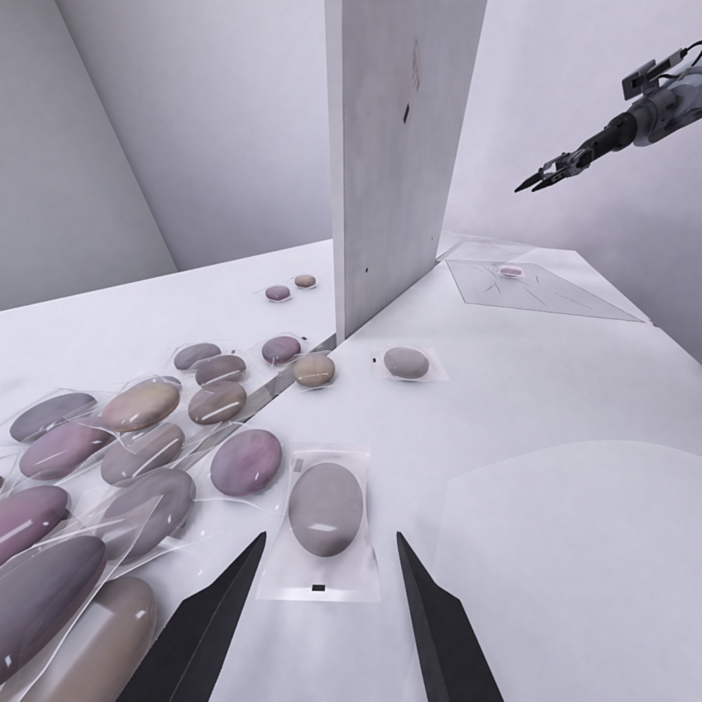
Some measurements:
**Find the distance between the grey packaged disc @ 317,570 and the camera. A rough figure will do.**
~11 cm

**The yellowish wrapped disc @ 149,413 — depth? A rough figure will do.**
~15 cm

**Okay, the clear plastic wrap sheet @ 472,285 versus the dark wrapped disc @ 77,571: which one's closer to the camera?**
the dark wrapped disc

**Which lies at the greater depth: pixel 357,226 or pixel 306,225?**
pixel 306,225

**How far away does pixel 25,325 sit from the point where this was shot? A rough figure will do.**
~32 cm

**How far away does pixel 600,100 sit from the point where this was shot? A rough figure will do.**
~68 cm

